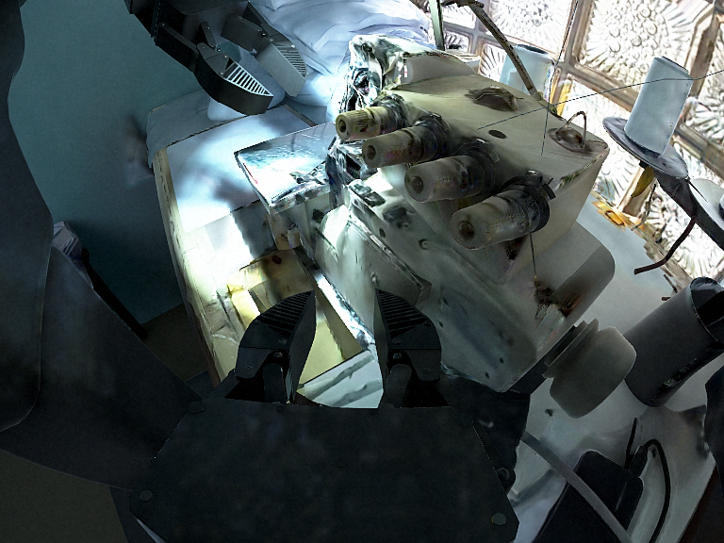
Q1. Out of the black cable near column 637, row 461 and the white thread cone near column 649, row 131, which is closer in?
A1. black cable

Q2. Say which is nearer to the lens: point column 283, row 156 or point column 578, row 136.
A2. point column 578, row 136

Q3. Need depth of point column 130, row 416 from the camera. [cm] No need to be exact. Leave out the unit.
A3. 24

